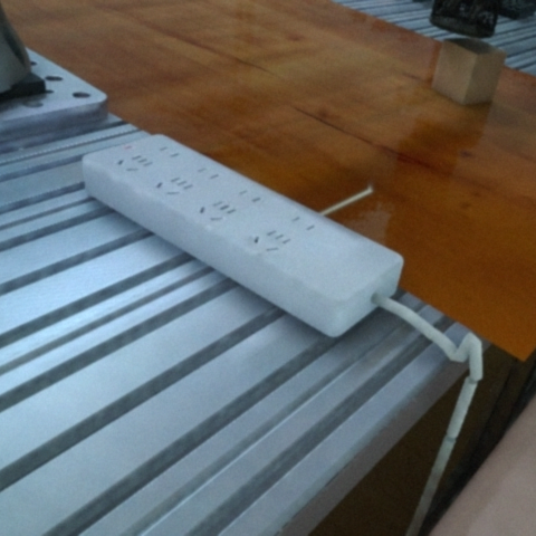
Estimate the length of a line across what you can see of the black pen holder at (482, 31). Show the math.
Real size: about 8.1 cm
Opposite edges: (429, 18), (498, 18)
Apparent size = 498 - 429 = 69 px
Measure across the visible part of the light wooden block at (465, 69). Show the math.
Real size: about 8.2 cm
Opposite edges: (437, 61), (498, 80)
Apparent size = sqrt((498 - 437)^2 + (80 - 61)^2) = 64 px
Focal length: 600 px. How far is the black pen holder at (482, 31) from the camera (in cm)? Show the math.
Distance = focal length * real size / apparent size = 600 * 8.1 / 69 = 70.4 cm
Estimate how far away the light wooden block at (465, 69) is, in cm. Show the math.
Distance = focal length * real size / apparent size = 600 * 8.2 / 64 = 76.9 cm
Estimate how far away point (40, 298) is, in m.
0.356
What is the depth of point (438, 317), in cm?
40.6
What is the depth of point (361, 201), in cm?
51.4
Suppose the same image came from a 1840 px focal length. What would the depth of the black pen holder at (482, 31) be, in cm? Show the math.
Distance = focal length * real size / apparent size = 1840 * 8.1 / 69 = 216.0 cm
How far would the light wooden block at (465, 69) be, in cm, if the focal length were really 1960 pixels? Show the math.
Distance = focal length * real size / apparent size = 1960 * 8.2 / 64 = 251.1 cm
